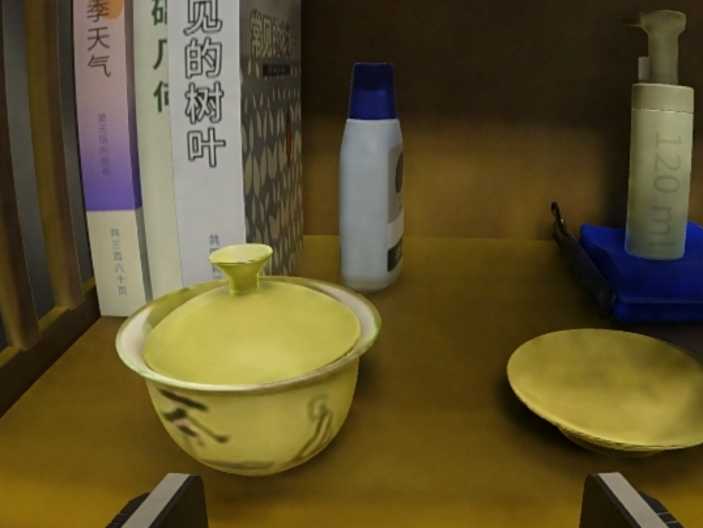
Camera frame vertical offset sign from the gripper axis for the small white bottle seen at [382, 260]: up
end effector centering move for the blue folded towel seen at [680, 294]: right 16.6 cm, up 2.8 cm
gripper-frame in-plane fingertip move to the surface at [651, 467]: right 9.7 cm, down 2.4 cm
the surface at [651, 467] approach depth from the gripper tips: 7.0 cm
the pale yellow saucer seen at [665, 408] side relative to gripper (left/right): right
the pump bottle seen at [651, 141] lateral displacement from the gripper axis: right 18.0 cm
